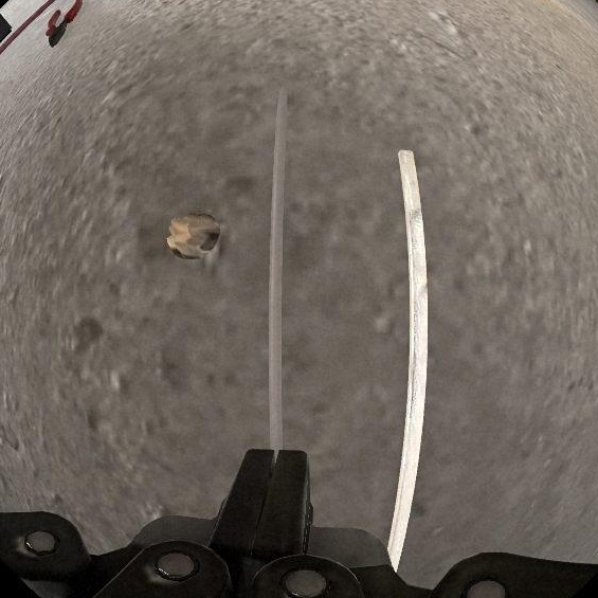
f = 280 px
Operator: Is the cream stick at (x=404, y=159) or point (x=186, y=531) the nearer one?
Robot: Point (x=186, y=531).
Operator: Taking depth into account, what's the distance between the small tan scrap at (x=184, y=232) and the cream stick at (x=404, y=159)? Don't use digits.
Robot: One hundred sixteen millimetres.
Operator: Distance of the thin grey rod at (x=276, y=342) from the lens? Don't use digits.
Robot: Sixty-three millimetres.
Operator: Camera distance of point (x=211, y=555)? Don't use digits.
Robot: Twenty-three millimetres.
Operator: Find the depth of the small tan scrap at (x=184, y=232). Don't use digits.
Robot: One hundred twenty-one millimetres.
Operator: What's the z-distance of point (x=240, y=555) from the camera? Don't use digits.
Robot: Twenty-seven millimetres.
Operator: Of point (x=421, y=272) and point (x=246, y=531), which one is farther from the camera?
Robot: Point (x=421, y=272).
Operator: What's the distance from my viewpoint to point (x=201, y=526)? Don't use digits.
Robot: Thirty-four millimetres.
